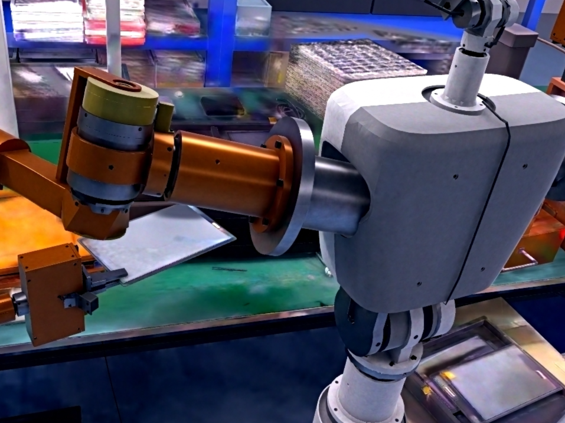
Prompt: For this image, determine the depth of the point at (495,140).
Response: 0.70 m

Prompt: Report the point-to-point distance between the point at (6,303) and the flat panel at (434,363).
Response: 0.95 m

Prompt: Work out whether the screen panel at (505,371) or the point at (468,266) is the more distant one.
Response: The screen panel at (505,371)

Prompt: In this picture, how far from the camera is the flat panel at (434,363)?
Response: 1.43 m

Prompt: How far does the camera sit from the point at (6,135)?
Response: 0.72 m

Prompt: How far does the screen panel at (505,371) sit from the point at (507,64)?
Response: 0.70 m

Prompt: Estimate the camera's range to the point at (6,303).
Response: 0.91 m

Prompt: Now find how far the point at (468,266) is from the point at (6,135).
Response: 0.61 m

